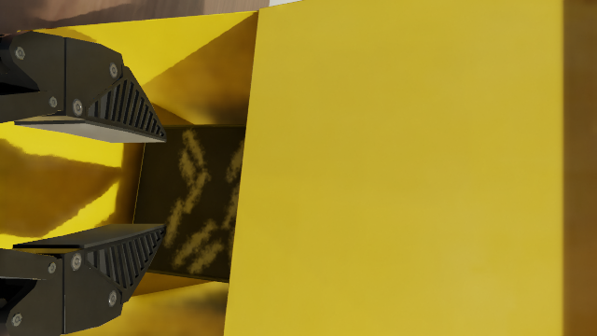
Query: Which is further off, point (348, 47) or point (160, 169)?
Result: Point (160, 169) is farther.
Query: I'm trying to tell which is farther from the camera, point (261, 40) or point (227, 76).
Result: That's point (227, 76).
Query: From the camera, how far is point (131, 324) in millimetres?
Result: Roughly 210 mm from the viewpoint.
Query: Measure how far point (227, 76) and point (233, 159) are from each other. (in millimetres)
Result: Roughly 53 mm.
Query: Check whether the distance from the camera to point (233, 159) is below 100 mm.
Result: No.
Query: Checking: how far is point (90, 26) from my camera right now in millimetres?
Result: 186 mm from the camera.
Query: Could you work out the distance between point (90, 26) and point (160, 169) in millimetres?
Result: It's about 110 mm.
